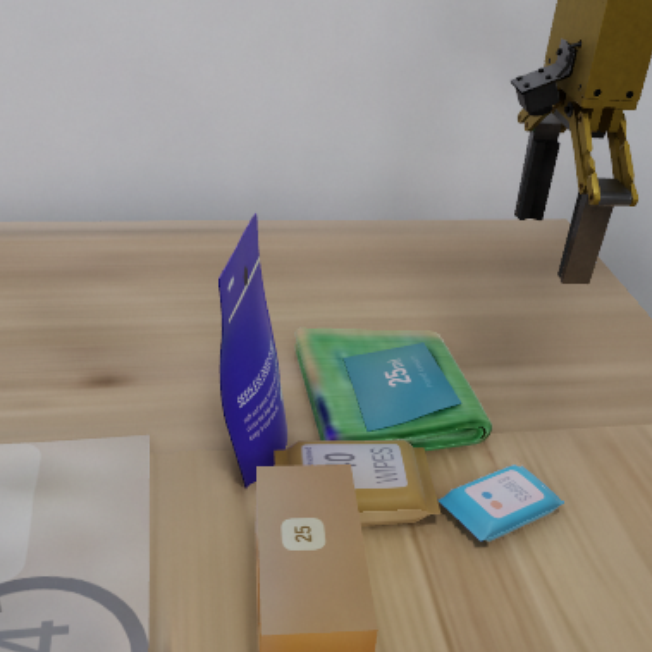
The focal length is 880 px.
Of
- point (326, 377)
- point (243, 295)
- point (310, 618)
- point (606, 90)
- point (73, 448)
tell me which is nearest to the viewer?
point (310, 618)

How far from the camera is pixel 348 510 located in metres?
0.606

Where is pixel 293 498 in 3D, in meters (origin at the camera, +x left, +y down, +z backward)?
(0.023, 0.121, -0.614)

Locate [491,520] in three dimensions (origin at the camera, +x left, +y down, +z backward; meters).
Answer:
(-0.130, 0.153, -0.683)

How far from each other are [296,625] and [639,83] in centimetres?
41.2

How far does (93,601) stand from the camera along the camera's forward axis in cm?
62.4

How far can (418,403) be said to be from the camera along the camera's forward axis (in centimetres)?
79.2

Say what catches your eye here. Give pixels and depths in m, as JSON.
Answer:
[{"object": "flat rectangular sheet", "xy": [43, 565], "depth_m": 0.651}, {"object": "teal flat sachet", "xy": [399, 386], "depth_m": 0.811}, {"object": "light blue pack", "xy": [479, 508], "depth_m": 0.694}, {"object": "long orange box", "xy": [310, 508], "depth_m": 0.606}]

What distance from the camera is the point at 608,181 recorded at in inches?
23.31

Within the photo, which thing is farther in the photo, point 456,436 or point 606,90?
point 456,436

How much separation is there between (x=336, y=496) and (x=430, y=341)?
0.308m

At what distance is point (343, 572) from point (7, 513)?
289mm

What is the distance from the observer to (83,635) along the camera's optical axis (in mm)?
599

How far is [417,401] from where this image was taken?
79.3cm

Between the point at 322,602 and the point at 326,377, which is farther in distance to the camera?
the point at 326,377

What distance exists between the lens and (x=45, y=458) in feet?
2.463

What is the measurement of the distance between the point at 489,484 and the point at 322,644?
0.249m

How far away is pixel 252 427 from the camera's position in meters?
0.725
